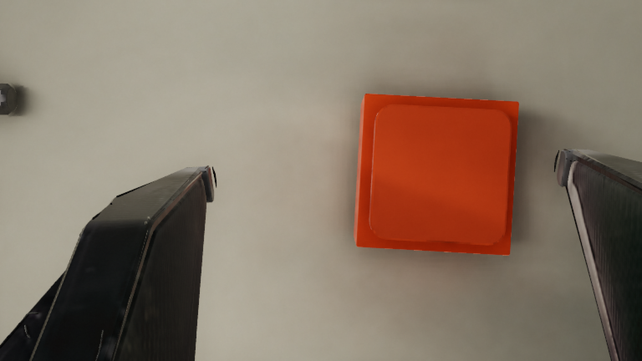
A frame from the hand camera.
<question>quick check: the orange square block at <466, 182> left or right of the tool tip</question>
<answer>Right, as far as I can tell.</answer>
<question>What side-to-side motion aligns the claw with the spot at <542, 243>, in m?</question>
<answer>0.042 meters right, approximately.</answer>
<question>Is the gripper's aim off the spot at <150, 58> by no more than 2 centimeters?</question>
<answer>nope</answer>
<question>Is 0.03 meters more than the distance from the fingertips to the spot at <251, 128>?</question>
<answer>nope</answer>
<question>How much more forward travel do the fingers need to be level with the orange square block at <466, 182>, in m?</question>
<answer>Roughly 0.026 meters.</answer>
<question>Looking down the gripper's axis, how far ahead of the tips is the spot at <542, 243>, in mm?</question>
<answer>The spot at <542, 243> is 38 millimeters ahead.</answer>
